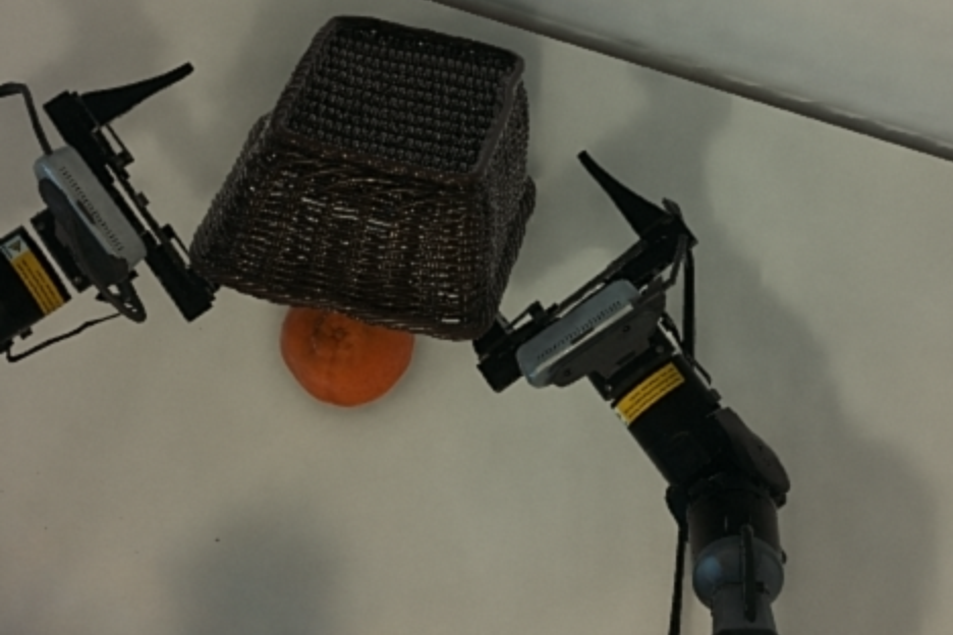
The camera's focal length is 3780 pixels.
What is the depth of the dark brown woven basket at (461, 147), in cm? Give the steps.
True span ≈ 20.1 cm
Edge pixels: (244, 142), (535, 208)
Span in pixels = √((535 − 244)² + (208 − 142)²) = 298 px
Depth = focal length × true span / span in pixels = 3780 × 20.1 / 298 = 255.0 cm
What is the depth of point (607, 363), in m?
2.370
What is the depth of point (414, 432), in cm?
259.5
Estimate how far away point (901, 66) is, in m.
2.452
